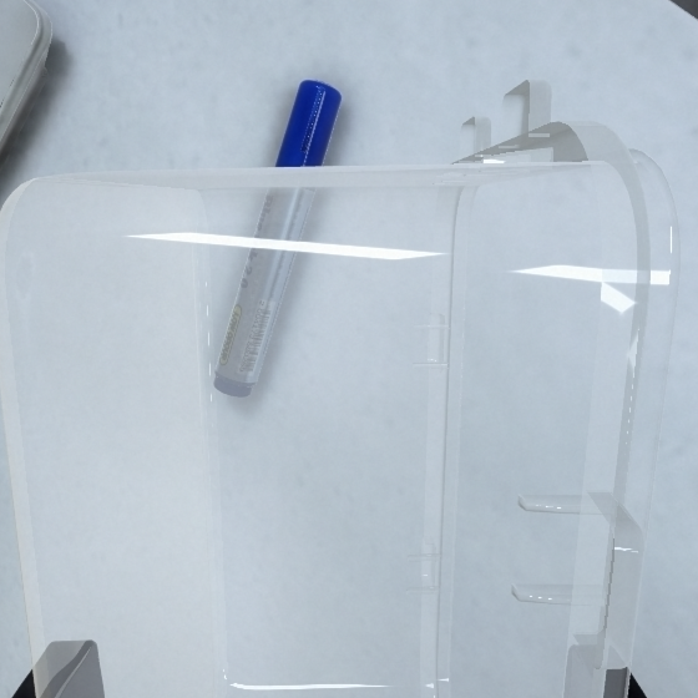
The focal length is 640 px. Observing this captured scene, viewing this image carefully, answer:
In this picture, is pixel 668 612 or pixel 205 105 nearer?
pixel 668 612

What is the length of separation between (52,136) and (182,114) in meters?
0.078

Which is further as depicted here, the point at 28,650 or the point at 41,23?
the point at 28,650

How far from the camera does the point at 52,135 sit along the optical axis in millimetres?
309

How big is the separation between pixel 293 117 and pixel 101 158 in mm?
113

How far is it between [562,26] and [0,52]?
0.795ft

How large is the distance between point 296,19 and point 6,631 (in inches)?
13.84

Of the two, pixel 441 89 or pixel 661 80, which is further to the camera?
pixel 441 89

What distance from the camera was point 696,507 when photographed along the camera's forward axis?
213mm

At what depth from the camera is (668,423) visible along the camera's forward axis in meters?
0.214

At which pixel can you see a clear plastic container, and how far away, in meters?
(400, 501), 0.075 meters

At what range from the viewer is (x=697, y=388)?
21.0 cm

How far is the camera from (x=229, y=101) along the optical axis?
0.882 feet

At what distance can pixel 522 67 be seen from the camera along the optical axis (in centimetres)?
22.2

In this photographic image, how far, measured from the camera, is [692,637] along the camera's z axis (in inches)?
8.56

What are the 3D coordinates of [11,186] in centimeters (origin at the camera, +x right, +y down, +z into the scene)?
(-17.2, -8.3, 32.3)

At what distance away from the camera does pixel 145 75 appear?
28.4 cm

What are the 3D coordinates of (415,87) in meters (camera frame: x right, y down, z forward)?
(0.025, -0.097, 0.237)
